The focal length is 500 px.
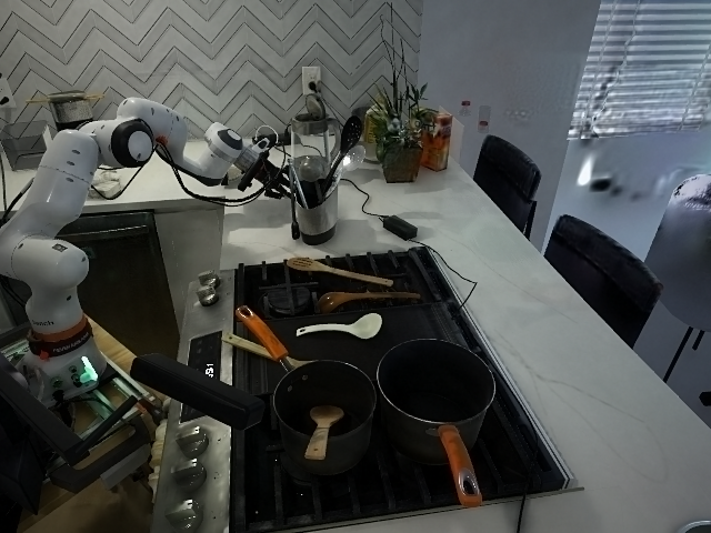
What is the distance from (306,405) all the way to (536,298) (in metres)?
0.688

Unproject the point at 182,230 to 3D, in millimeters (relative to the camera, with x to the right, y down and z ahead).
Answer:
(-652, -137, 1857)

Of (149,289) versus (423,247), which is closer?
(423,247)

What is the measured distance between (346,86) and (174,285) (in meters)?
1.172

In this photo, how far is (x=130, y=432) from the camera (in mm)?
1132

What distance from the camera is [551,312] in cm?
124.8

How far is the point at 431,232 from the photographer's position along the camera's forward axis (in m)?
1.580

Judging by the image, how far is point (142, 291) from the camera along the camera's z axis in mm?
1965

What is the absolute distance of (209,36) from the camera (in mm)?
2074

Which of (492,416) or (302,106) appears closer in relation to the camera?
(492,416)

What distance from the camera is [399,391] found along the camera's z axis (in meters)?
0.952

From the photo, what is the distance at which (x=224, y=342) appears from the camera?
112.6cm

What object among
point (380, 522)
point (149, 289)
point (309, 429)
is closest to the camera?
point (380, 522)

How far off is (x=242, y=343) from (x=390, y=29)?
1.684m

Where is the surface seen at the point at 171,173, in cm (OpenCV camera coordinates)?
(-73.5, -37.1, 196.5)

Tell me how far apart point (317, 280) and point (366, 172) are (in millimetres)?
736

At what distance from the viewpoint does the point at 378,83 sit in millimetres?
2307
